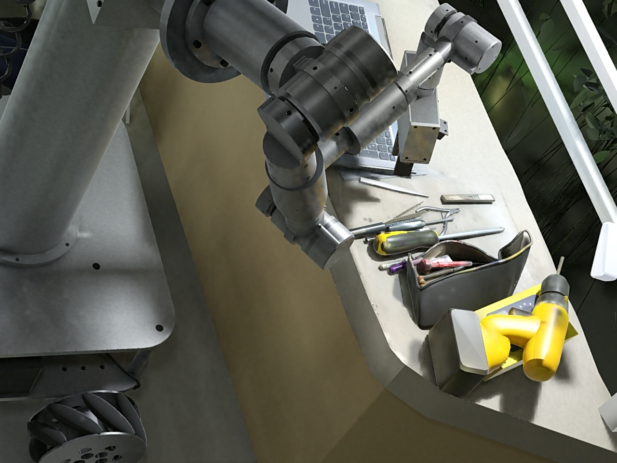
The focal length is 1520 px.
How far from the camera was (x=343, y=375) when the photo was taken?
236.4 centimetres

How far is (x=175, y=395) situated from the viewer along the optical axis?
264.6 cm

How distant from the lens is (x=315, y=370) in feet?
8.009

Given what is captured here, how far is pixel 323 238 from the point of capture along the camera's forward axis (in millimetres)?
1898

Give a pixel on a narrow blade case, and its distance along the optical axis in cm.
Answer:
[486,197], 244.4 cm

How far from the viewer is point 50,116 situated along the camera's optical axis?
81.56 inches

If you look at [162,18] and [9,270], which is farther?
[9,270]

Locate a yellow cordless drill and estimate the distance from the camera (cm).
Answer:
(454, 340), 215.9 cm

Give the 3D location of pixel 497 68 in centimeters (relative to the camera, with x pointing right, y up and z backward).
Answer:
(42.1, 36.3, -338.4)

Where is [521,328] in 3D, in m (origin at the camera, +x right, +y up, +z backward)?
(0.309, -0.140, -2.203)

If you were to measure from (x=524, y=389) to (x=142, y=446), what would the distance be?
61.1 centimetres

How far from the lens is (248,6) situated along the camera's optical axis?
1667 mm

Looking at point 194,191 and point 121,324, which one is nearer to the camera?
point 121,324

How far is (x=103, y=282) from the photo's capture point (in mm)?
2359

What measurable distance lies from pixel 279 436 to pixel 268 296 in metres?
0.236

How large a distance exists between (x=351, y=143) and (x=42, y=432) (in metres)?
0.725

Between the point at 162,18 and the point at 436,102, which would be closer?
the point at 162,18

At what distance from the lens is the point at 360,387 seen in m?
2.321

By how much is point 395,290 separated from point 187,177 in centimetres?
70.3
